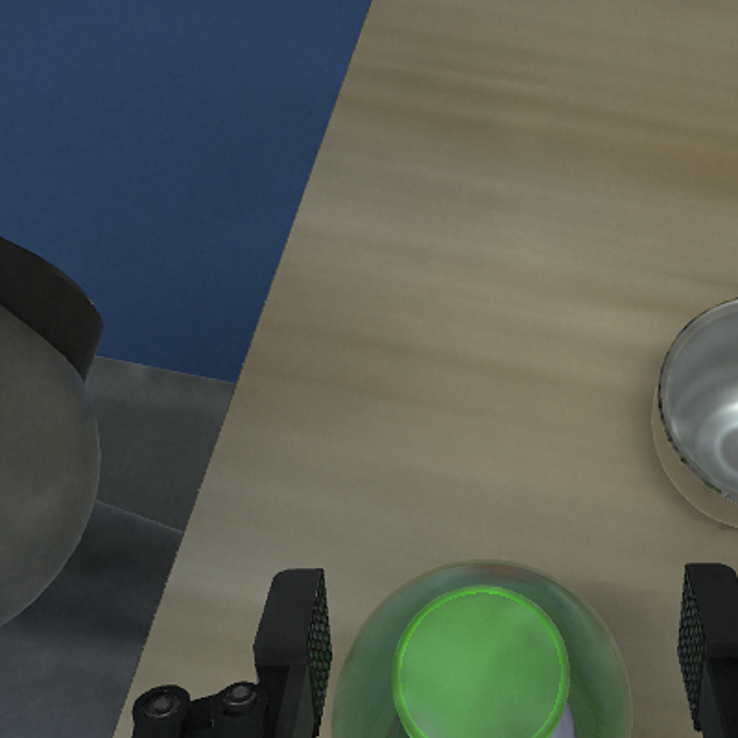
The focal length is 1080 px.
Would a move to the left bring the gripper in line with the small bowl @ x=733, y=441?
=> No.
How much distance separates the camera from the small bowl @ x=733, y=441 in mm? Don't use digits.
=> Four hundred twelve millimetres.
